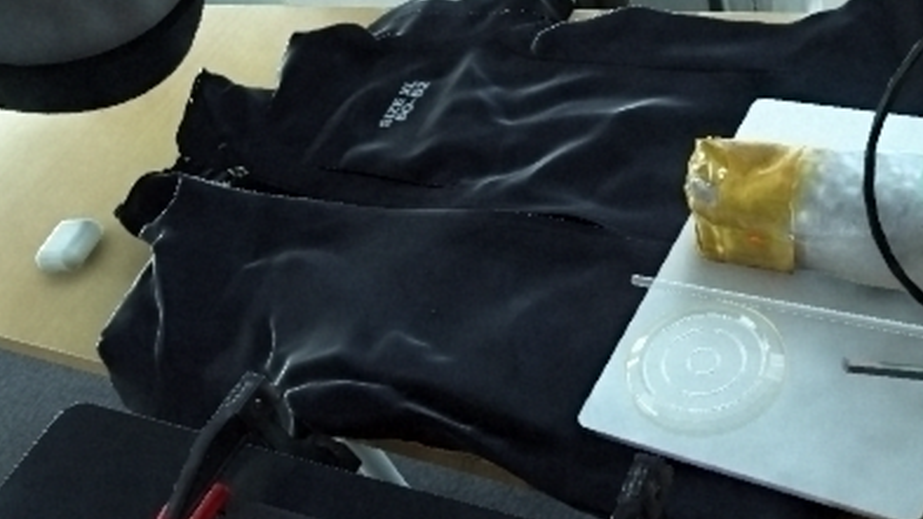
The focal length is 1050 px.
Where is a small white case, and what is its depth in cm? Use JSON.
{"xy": [69, 250], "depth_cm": 90.3}
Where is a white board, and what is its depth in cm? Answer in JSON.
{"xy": [837, 437], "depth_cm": 56.9}
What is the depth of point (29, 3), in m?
0.302
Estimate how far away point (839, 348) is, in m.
0.607
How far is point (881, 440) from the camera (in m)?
0.562
